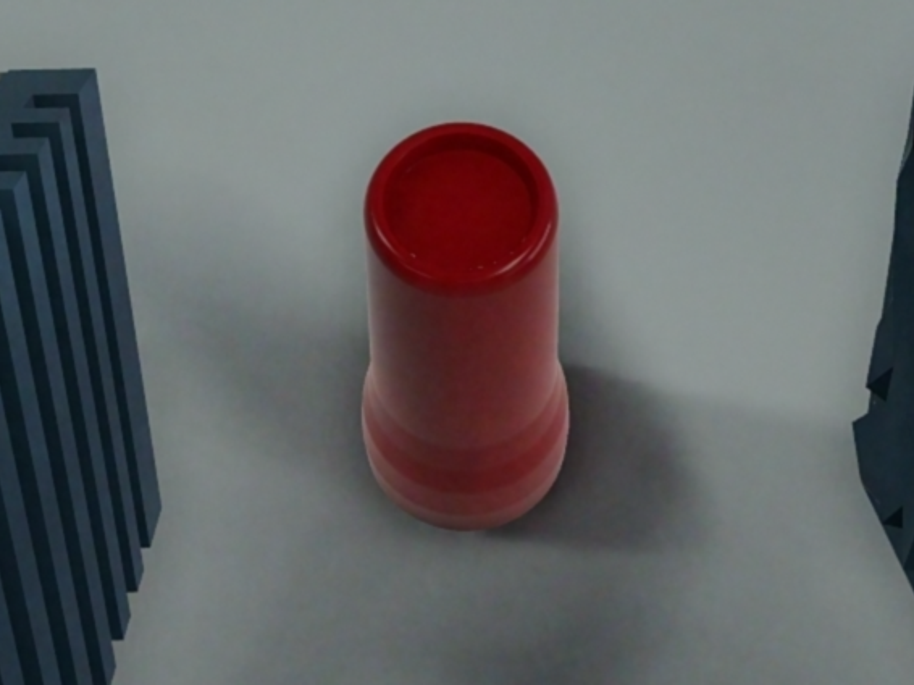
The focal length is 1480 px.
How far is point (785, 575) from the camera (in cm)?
10.2
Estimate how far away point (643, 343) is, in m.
0.107
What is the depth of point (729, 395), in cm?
10.6
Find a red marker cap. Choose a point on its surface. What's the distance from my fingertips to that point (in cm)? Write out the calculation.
Where the fingertips would meet: pixel (497, 298), depth ≈ 7.5 cm
Red marker cap: pixel (431, 239), depth ≈ 7.5 cm
Ahead = object depth − fingertip depth = 7.5 − 7.5 = 0.0 cm
Right of the fingertips ≈ -0.3 cm
Down from the fingertips ≈ -0.3 cm
Distance = √(ahead² + right² + down²) = √(0.0² + (-0.3)² + (-0.3)²) = 0.4 cm
